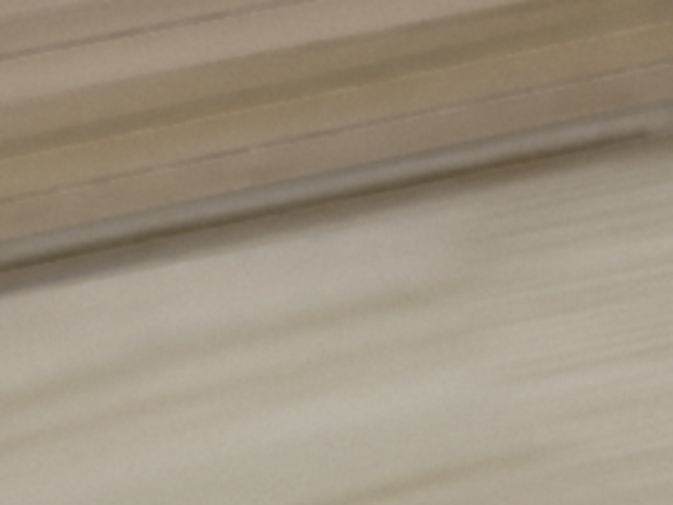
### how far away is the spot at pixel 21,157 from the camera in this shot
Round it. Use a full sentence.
The camera sees the spot at pixel 21,157 at a depth of 14 in.

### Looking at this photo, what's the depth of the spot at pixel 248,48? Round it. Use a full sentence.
The distance from the camera to the spot at pixel 248,48 comes out to 14 in.

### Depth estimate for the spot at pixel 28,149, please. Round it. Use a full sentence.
From where the picture was taken, the spot at pixel 28,149 is about 14 in away.

